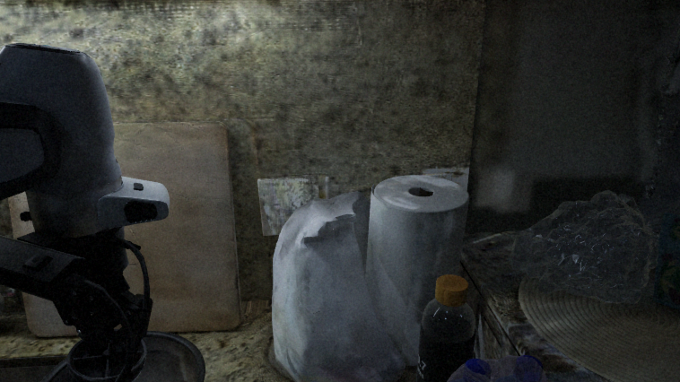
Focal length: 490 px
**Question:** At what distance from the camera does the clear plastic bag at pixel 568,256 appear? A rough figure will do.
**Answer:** 0.75 meters

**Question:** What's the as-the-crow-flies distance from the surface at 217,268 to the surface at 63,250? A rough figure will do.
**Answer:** 0.40 meters

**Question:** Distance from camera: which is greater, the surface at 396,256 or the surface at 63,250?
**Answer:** the surface at 396,256

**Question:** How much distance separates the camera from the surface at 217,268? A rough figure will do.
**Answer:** 0.87 meters

